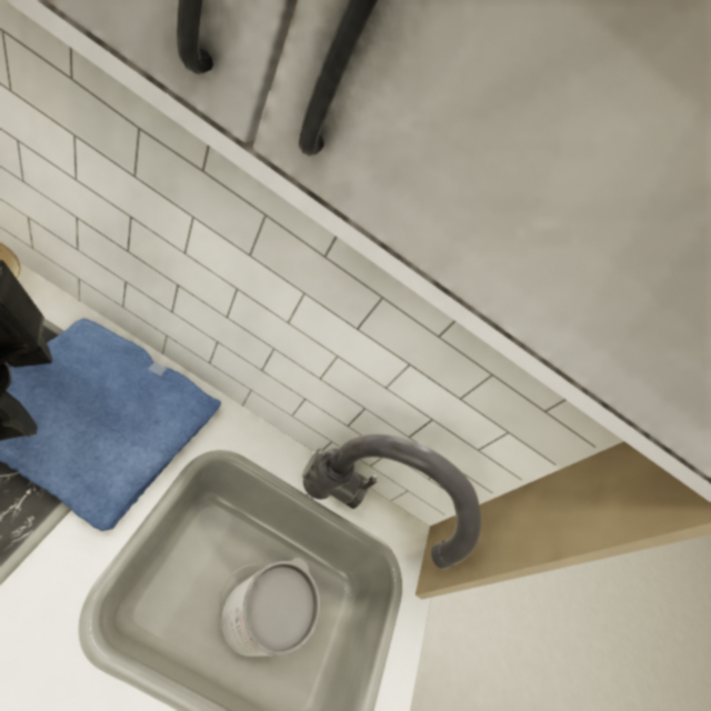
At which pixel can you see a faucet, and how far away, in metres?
[444, 556], 0.346 metres

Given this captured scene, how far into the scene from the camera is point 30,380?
33.3cm

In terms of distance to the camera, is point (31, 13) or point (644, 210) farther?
point (31, 13)

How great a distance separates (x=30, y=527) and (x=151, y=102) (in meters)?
0.303

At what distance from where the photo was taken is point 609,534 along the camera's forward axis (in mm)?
256

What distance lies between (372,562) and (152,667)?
209mm

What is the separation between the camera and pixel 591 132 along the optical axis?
13.1 cm

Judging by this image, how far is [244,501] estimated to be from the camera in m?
0.414

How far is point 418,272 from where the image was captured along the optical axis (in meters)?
0.186

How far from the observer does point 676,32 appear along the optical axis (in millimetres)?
111

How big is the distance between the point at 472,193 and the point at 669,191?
64 mm

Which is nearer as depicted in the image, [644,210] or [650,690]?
[644,210]

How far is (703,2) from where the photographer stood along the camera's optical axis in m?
0.106

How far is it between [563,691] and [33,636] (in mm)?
1447

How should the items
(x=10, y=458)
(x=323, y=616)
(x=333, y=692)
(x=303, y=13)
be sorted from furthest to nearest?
(x=323, y=616), (x=333, y=692), (x=10, y=458), (x=303, y=13)

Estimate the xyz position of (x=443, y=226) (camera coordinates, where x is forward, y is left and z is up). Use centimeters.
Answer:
(16.7, -3.7, 5.4)

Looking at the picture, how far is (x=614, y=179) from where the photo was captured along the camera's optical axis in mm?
137

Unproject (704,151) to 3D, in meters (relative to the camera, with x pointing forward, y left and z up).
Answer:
(0.125, -0.110, 0.064)
